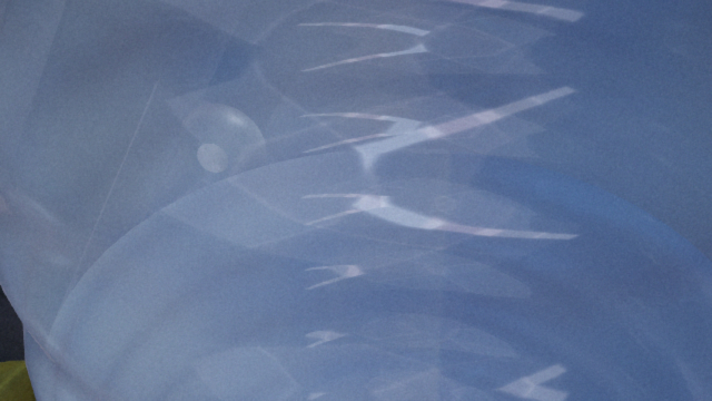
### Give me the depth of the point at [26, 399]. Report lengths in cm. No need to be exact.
About 9 cm

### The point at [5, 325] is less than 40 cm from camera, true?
Yep

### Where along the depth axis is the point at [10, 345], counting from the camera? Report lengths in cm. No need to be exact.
About 15 cm

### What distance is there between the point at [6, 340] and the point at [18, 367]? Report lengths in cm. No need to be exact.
About 7 cm

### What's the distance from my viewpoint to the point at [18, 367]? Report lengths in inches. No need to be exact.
About 3 in

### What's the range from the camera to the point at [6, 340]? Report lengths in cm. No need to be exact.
About 15 cm

